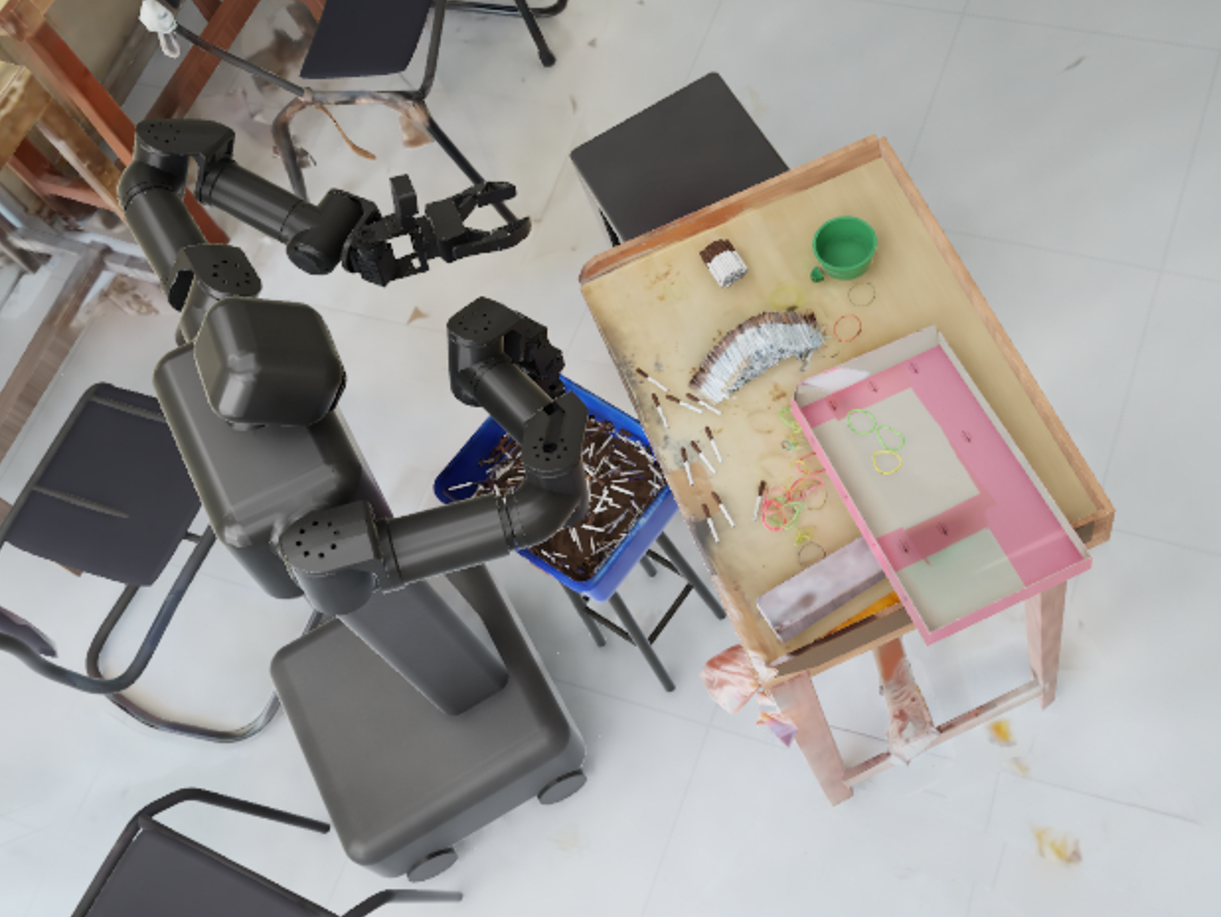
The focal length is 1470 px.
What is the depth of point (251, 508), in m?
1.82
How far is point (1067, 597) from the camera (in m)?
2.84
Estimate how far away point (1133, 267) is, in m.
3.12
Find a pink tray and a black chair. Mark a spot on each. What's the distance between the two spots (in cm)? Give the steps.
Pink tray: at (925, 530), depth ~ 203.2 cm
Black chair: at (105, 491), depth ~ 279.6 cm
Gap across the image ~ 147.6 cm
Depth gap = 279.6 - 203.2 = 76.4 cm
Distance = sqrt(gap across the image**2 + depth gap**2) = sqrt(147.6**2 + 76.4**2) = 166.2 cm
